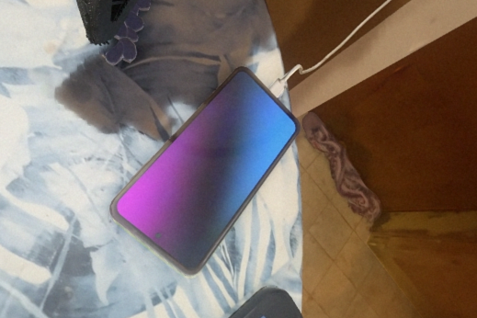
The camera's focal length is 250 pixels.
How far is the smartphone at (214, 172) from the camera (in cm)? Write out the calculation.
Actual size ≈ 7.7 cm
Opposite edges: (171, 135), (249, 203)
Apparent size = √((249 - 171)² + (203 - 135)²) = 103 px
Depth = focal length · actual size / apparent size = 250 · 7.7 / 103 = 18.7 cm
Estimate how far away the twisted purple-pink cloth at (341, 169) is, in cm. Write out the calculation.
Actual size ≈ 63.4 cm
Opposite edges: (305, 115), (375, 219)
Apparent size = √((375 - 305)² + (219 - 115)²) = 125 px
Depth = focal length · actual size / apparent size = 250 · 63.4 / 125 = 126.8 cm
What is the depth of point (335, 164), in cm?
122.2
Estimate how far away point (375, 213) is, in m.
1.258
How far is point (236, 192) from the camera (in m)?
0.190
